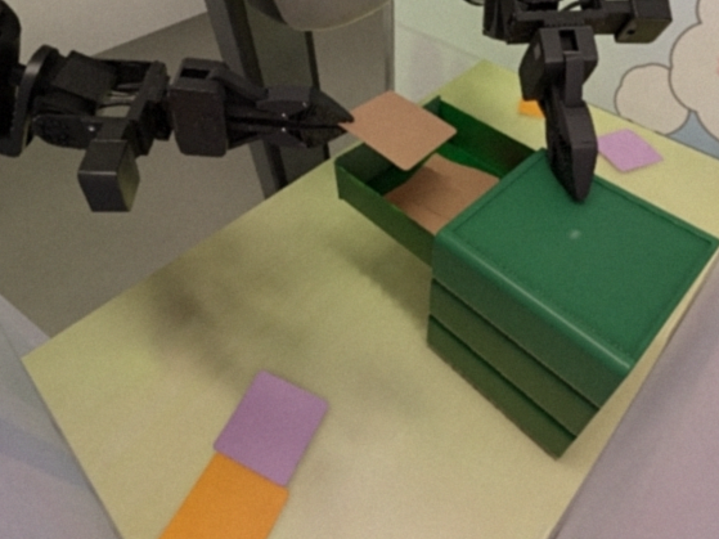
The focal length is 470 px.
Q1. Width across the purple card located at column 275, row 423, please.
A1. About 9.8 centimetres

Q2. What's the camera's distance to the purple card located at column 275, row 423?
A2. About 54.7 centimetres

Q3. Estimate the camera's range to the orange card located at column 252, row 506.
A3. About 49.4 centimetres

